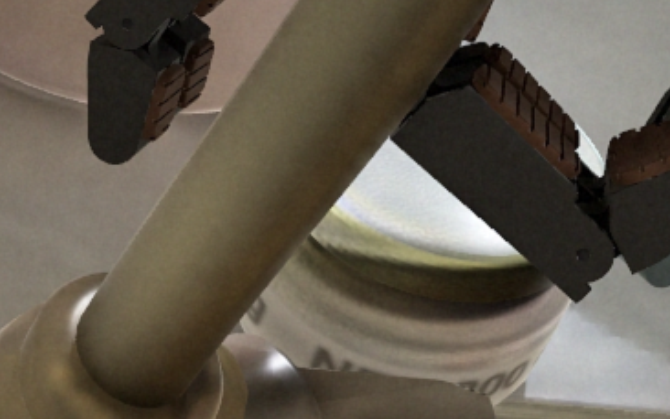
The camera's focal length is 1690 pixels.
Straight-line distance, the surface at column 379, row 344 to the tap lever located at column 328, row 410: 2.9cm.
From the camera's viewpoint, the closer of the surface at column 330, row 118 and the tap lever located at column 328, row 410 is the surface at column 330, row 118.
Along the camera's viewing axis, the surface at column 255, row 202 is 25.8cm out.
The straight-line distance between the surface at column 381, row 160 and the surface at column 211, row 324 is 12.1cm.
